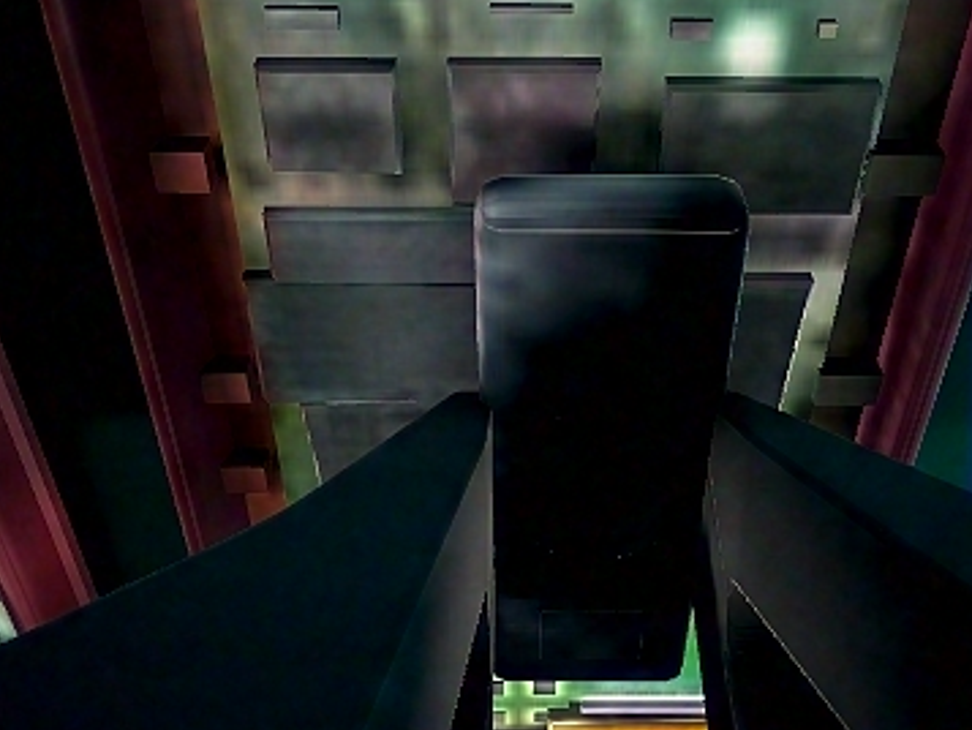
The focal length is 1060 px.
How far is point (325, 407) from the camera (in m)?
0.080
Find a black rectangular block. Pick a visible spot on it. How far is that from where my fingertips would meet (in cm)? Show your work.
Where the fingertips would meet: at (592, 467), depth ≈ 7.9 cm
Black rectangular block: at (597, 399), depth ≈ 6.7 cm
Ahead = object depth - fingertip depth = 6.7 - 7.9 = -1.2 cm
Right of the fingertips ≈ 0.0 cm
Down from the fingertips ≈ -0.6 cm
Distance = √(ahead² + right² + down²) = √((-1.2)² + 0.0² + (-0.6)²) = 1.3 cm
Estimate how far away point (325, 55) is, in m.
0.065
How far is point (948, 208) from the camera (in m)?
0.069
